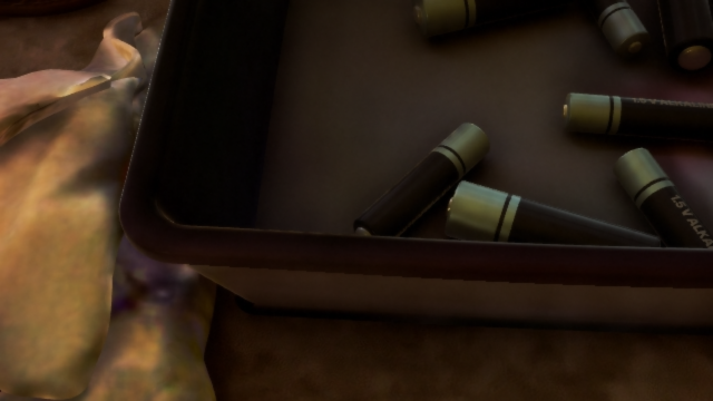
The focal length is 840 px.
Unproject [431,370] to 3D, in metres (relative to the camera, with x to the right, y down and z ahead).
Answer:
(0.018, 0.040, 0.197)

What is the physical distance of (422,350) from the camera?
200mm

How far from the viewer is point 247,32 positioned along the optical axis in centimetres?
22.7

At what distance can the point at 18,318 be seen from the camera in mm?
155

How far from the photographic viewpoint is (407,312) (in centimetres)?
20.2

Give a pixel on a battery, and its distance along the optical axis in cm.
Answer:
(652, 179), 20.6 cm

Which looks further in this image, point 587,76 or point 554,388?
point 587,76

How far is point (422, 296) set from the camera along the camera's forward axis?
18.3 cm

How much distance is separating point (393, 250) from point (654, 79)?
12.3 cm

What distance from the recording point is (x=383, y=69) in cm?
24.5

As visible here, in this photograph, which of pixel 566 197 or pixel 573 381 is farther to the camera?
pixel 566 197

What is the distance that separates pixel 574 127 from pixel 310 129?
71 millimetres

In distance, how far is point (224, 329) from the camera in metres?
0.20

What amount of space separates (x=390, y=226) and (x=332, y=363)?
0.116 feet

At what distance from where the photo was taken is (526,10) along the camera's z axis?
250 millimetres

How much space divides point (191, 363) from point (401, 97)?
0.10m

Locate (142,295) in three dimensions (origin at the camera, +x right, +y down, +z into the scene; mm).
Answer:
(-47, 21, 185)
